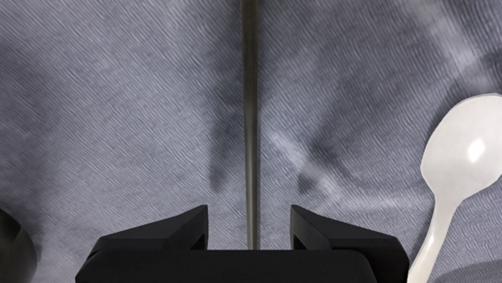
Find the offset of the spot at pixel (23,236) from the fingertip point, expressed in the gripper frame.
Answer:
Left: 105 mm, down: 15 mm, forward: 10 mm.
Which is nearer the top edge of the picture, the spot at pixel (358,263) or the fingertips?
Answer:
The fingertips.
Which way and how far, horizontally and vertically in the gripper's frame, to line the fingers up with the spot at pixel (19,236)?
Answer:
Left: 105 mm, down: 13 mm.
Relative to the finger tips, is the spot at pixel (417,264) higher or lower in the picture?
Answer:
Lower.
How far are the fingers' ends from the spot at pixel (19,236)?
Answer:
About 107 mm.
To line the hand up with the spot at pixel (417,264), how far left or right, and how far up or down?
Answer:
Right: 79 mm, down: 29 mm.
